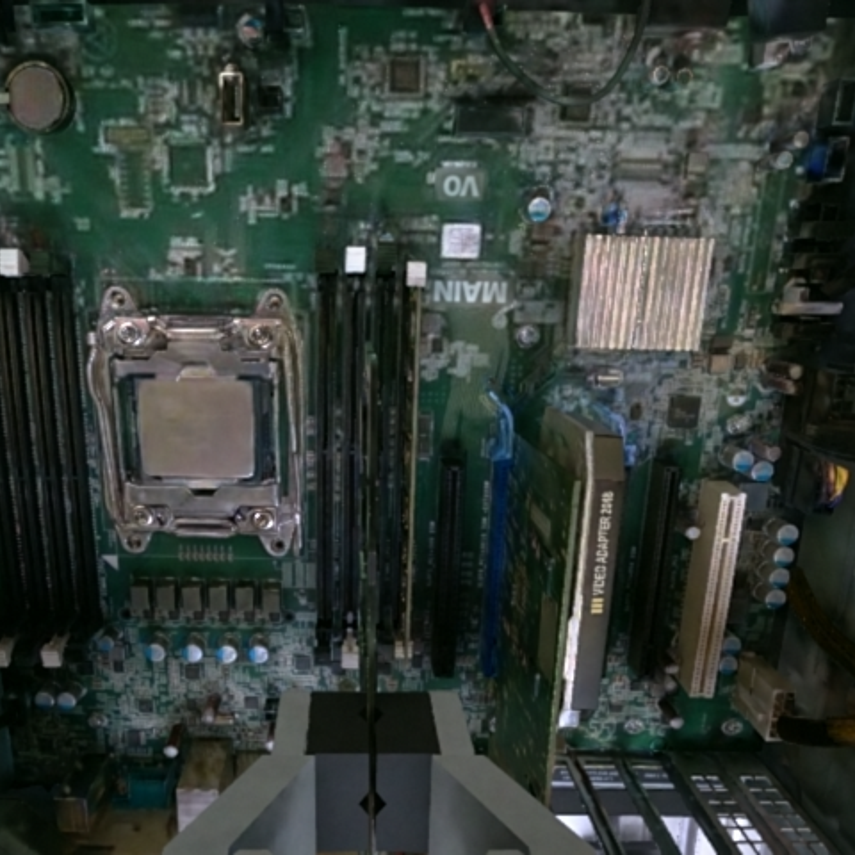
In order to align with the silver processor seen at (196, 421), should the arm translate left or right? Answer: Left
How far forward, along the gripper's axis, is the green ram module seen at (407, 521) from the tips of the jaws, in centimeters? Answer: 11.4 cm
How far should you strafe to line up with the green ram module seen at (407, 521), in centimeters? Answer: 1.7 cm right
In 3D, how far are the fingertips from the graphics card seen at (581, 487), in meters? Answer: 0.096 m
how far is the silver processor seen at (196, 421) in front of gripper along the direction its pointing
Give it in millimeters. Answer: 131 mm
